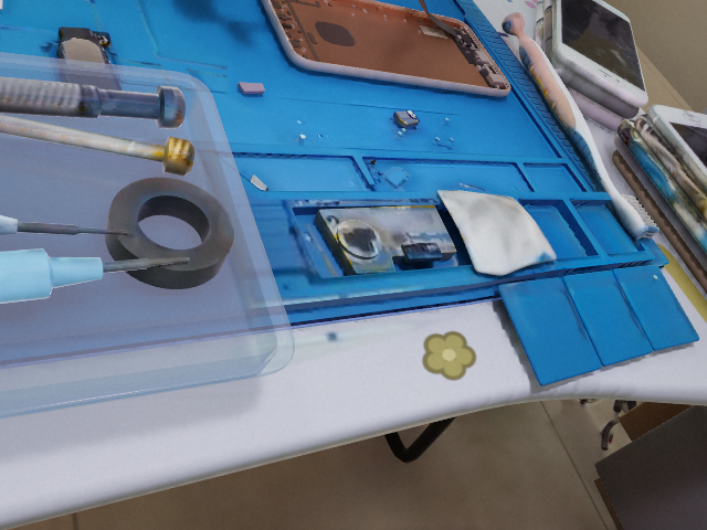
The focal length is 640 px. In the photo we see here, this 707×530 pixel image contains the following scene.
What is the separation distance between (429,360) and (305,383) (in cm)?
5.4

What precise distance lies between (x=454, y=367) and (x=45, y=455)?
14.5cm

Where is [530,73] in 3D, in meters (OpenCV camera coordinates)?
(0.120, -0.130, 0.431)

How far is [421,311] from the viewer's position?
0.857ft

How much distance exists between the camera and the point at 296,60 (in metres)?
0.32

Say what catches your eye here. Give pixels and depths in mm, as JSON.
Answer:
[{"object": "brown phone housing", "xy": [337, 36], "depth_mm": 361}, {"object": "dark grey tape roll", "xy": [166, 192], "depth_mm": 207}, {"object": "light blue screwdriver", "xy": [14, 278], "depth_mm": 161}]

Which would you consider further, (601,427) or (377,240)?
(601,427)

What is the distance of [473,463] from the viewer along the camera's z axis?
0.78 m

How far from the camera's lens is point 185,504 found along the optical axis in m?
0.60

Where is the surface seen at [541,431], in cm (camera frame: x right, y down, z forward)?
(25.4, 22.5, 85.9)

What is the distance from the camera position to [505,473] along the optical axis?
0.79 m

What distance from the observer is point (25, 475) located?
16.5cm

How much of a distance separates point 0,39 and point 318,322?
0.554 feet

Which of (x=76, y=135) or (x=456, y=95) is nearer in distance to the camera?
(x=76, y=135)

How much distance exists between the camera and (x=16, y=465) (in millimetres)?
166

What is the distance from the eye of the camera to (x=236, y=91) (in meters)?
0.30

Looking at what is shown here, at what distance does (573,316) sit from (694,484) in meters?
0.33

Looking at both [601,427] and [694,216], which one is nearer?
[694,216]
